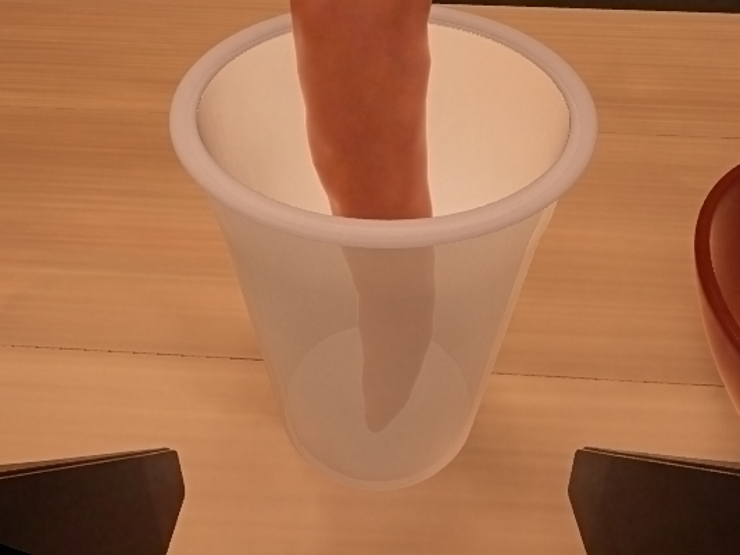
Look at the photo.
Q1. Please determine whether the spot at [258, 497] is closer to the camera than the white tub at [375, 335]. Reply YES or NO.
A1. NO

Q2. Please determine whether the spot at [228, 337] is closer to the camera than the spot at [642, 115]. Reply YES or NO.
A2. YES

Q3. Please determine whether the spot at [528, 347] is closer to the camera than the spot at [690, 469]. Reply YES or NO.
A3. NO

Q4. Please determine whether the spot at [710, 279] is closer to the camera than the spot at [569, 6]. Reply YES or NO.
A4. YES

Q5. Can you measure the white tub at [375, 335] to the spot at [258, 497]?
A5. approx 9.4 centimetres

Q6. How far is the spot at [690, 469] away from the spot at [642, 115]?
A6. About 31.3 centimetres, straight-line.

